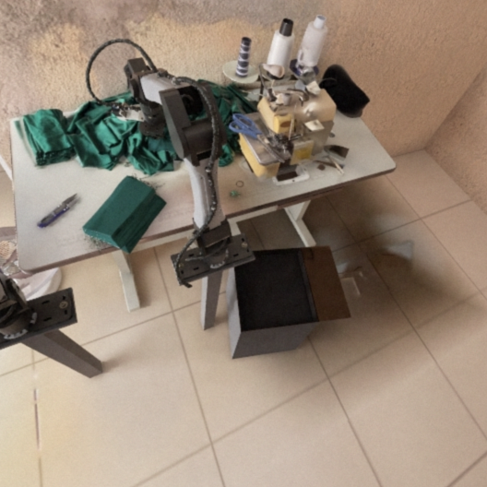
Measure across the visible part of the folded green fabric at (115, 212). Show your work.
Physical size ≈ 18.9 cm
Edges: (96, 235), (143, 180)
Size in the image = sqrt((143 - 96)^2 + (235 - 180)^2) = 72 px
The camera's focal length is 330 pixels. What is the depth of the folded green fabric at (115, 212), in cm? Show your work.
Depth = focal length * physical size / size in the image = 330 * 18.9 / 72 = 86.6 cm
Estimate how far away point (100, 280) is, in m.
1.485
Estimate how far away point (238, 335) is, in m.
1.166
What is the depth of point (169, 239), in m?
1.473
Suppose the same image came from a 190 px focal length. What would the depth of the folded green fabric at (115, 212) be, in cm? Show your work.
Depth = focal length * physical size / size in the image = 190 * 18.9 / 72 = 49.9 cm
